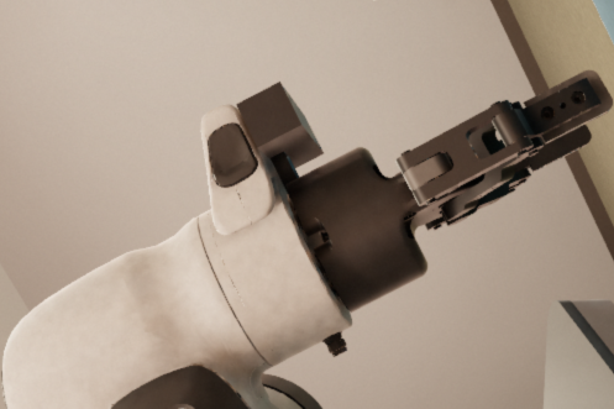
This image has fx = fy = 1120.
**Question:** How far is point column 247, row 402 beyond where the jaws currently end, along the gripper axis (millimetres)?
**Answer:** 363 mm

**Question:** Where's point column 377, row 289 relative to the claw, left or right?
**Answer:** right

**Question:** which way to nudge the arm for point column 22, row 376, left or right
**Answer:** left

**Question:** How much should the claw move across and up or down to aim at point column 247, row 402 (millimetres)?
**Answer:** 10 mm to the right, 192 mm down

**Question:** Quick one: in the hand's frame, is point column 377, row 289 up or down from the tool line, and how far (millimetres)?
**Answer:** 146 mm down

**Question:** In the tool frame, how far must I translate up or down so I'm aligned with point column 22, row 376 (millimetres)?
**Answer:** 187 mm down

